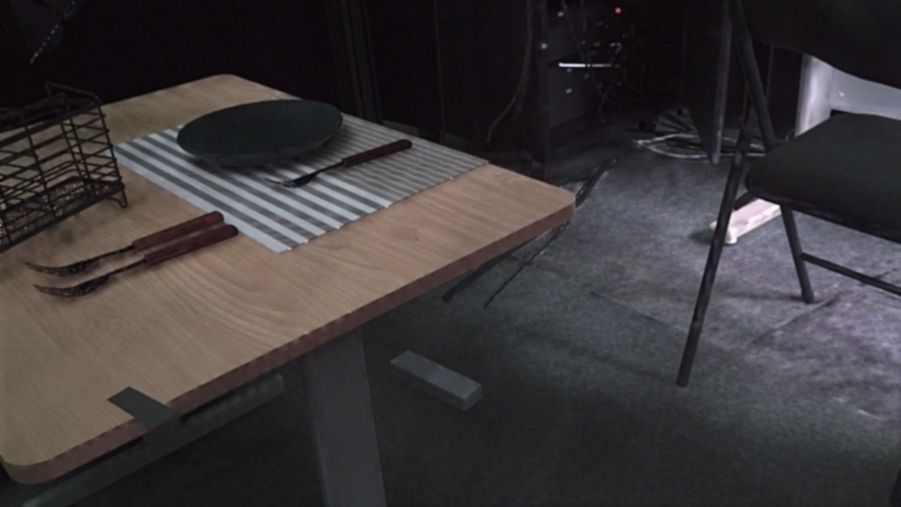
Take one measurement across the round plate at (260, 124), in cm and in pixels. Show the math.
True size ≈ 20.7 cm
Opposite edges: (178, 144), (342, 121)
Apparent size = √((342 - 178)² + (144 - 121)²) = 166 px
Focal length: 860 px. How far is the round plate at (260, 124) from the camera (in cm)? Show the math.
Depth = focal length × true size / apparent size = 860 × 20.7 / 166 = 107.2 cm
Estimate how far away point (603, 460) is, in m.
1.439
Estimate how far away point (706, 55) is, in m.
2.216
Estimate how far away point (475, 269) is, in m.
2.043
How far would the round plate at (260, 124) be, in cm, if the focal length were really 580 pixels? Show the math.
Depth = focal length × true size / apparent size = 580 × 20.7 / 166 = 72.3 cm
